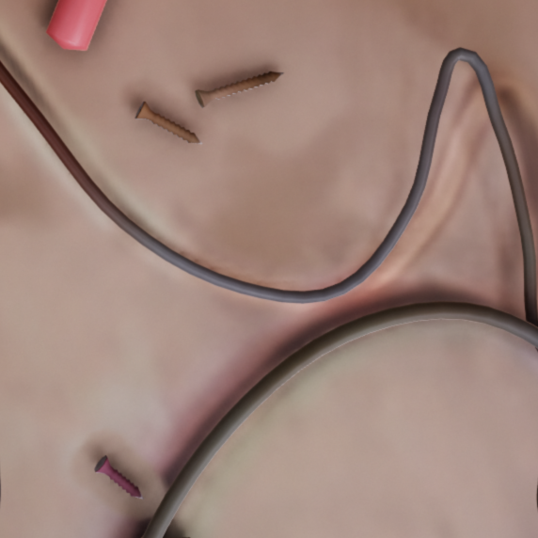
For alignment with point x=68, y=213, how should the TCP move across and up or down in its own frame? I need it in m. 0.049 metres to the left / 0.017 metres down
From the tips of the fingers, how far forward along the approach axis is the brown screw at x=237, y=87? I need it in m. 0.198 metres
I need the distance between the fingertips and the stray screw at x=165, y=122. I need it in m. 0.193 metres
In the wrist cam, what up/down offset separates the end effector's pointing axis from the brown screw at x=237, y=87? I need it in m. 0.019 metres up
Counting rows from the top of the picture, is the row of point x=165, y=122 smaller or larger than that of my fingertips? smaller
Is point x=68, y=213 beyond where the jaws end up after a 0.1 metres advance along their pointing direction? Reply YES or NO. YES
